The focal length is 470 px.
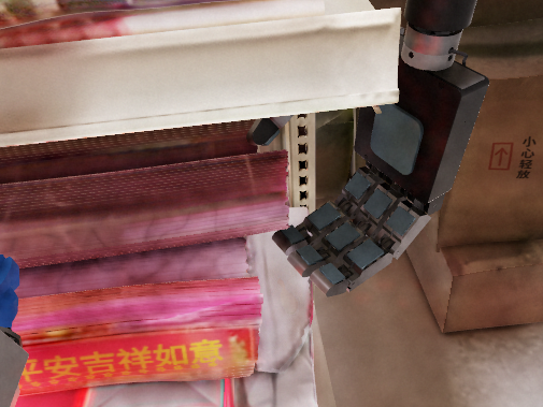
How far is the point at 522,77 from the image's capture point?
0.915m

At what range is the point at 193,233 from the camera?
430mm

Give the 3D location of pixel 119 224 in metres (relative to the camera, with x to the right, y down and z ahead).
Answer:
(-0.133, 0.019, 0.412)

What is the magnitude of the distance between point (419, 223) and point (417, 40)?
184 mm

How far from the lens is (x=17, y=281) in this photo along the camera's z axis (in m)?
0.341

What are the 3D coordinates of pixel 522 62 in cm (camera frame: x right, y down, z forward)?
(51.2, -28.8, 96.3)

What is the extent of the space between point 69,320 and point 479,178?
87.8 centimetres

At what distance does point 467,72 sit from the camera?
37.1cm

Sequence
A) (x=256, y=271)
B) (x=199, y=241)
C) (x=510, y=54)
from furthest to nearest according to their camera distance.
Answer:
(x=510, y=54), (x=256, y=271), (x=199, y=241)

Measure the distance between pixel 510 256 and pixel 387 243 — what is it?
0.776m

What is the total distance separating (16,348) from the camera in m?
0.224

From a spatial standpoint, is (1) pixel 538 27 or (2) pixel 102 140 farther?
(1) pixel 538 27

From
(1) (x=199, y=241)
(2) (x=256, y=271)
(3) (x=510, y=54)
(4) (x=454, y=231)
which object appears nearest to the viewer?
(1) (x=199, y=241)

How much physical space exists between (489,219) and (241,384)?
848 mm

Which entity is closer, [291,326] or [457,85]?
[457,85]

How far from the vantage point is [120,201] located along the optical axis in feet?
1.359

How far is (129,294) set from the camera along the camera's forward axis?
0.399 meters

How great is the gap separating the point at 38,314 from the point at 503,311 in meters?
1.206

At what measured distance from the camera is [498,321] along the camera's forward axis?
1.295 meters

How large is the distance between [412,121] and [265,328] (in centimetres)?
23.5

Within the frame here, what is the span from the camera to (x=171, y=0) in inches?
6.61

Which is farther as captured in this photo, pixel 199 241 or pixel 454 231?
pixel 454 231

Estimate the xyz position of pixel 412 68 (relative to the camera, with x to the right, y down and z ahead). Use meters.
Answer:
(0.114, -0.110, 0.382)
